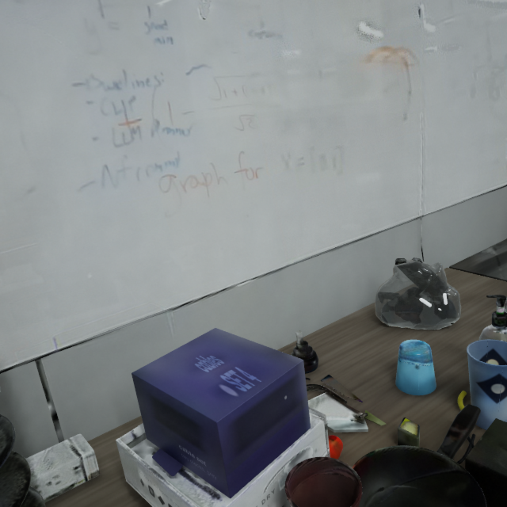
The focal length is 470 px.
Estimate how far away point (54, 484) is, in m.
0.752
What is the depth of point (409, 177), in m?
1.315
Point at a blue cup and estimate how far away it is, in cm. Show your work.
Position in the image: (420, 369)
Edge pixels: (415, 340), (415, 395)
Span in the image = 395 - 340 = 55 px
Physical span ≈ 10.6 cm
Depth = focal length × physical span / span in the image = 470 × 10.6 / 55 = 90.6 cm
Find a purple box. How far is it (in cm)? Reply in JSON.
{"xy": [192, 407], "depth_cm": 53.7}
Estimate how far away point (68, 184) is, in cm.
79.0
